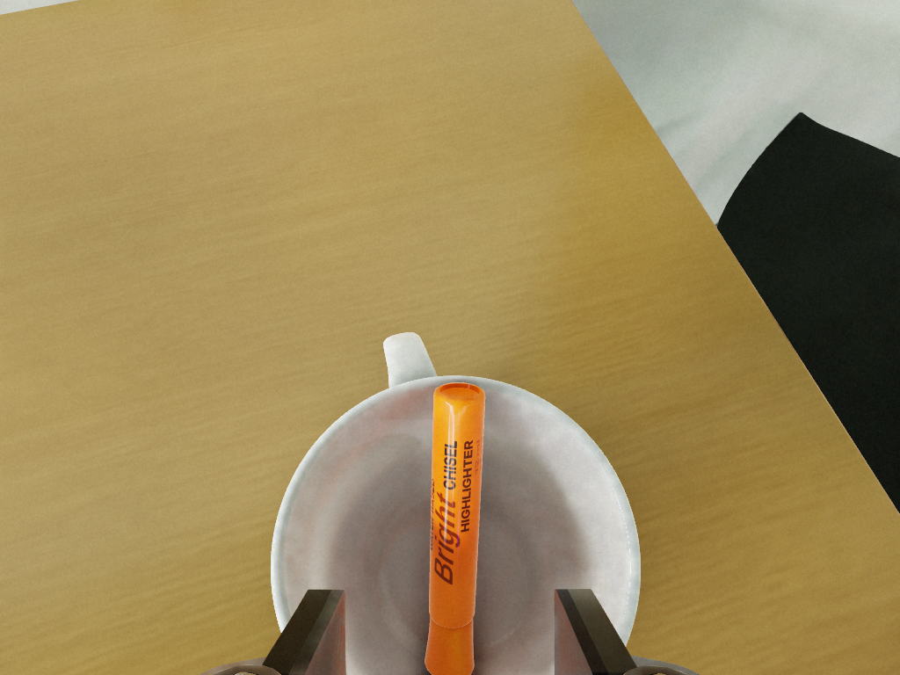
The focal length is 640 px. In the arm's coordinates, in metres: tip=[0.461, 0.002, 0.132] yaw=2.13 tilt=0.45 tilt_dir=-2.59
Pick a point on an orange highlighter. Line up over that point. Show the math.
Orange highlighter: at (452, 569)
Going straight down, the gripper lands at: (448, 650)
Offset right in the image ~ 0.001 m
Offset up in the image ~ 0.026 m
Image right, in the arm's axes = (cos(yaw), sin(yaw)) = (cos(2.13), sin(2.13)) = (-0.531, 0.848)
Image up, in the arm's axes = (-sin(yaw), cos(yaw)) = (-0.848, -0.531)
Move = offset right * image right + offset up * image up = 0.001 * (-0.531, 0.848) + 0.026 * (-0.848, -0.531) = (-0.023, -0.013) m
Target = tip + move = (0.461, 0.002) + (-0.023, -0.013) = (0.438, -0.011) m
Length of the move = sqrt((-0.023)**2 + (-0.013)**2) = 0.026 m
Lined up before the move (within 0.02 m)? 0.026 >= 0.02, so no
